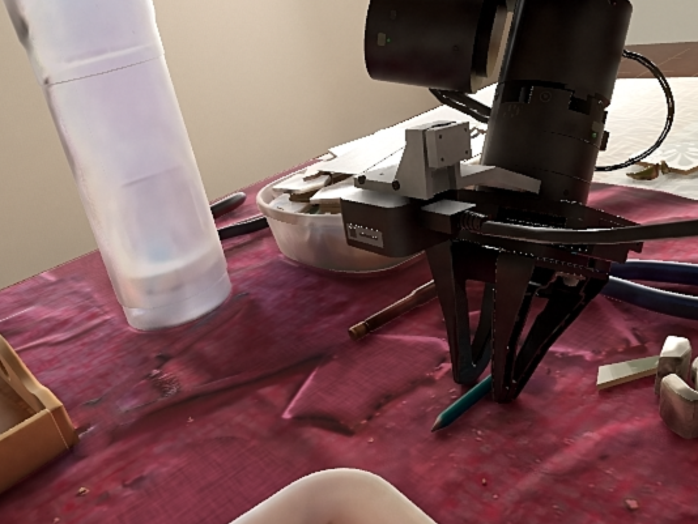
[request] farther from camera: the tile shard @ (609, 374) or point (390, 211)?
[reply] The tile shard @ (609, 374) lies farther out.
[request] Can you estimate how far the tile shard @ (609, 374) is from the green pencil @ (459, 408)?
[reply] 0.078 m
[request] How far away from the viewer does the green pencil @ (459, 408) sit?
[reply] 0.326 m, roughly.
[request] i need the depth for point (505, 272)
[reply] Roughly 0.297 m from the viewpoint.
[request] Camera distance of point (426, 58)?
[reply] I'd estimate 0.324 m.
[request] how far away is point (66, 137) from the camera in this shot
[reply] Approximately 0.425 m.
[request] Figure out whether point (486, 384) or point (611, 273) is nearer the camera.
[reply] Point (486, 384).
